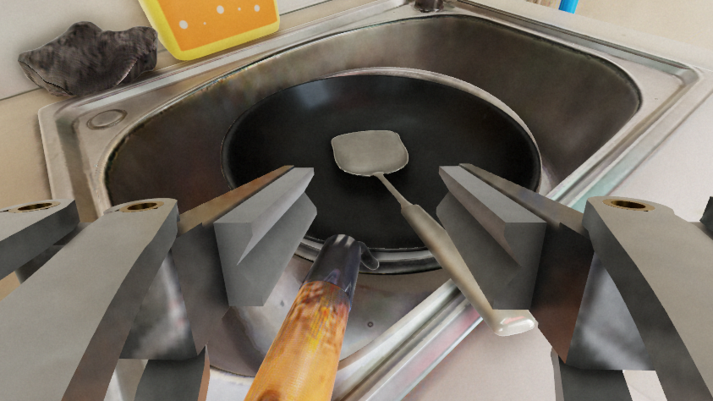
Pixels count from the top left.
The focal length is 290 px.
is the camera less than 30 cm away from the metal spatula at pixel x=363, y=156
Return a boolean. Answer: False
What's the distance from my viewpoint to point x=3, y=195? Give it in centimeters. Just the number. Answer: 23.0
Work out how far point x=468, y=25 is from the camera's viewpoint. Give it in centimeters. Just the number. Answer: 44.7
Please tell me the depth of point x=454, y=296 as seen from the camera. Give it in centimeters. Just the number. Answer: 16.6
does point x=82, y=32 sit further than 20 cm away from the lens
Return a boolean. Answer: True
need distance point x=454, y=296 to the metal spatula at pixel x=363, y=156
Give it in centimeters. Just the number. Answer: 27.0
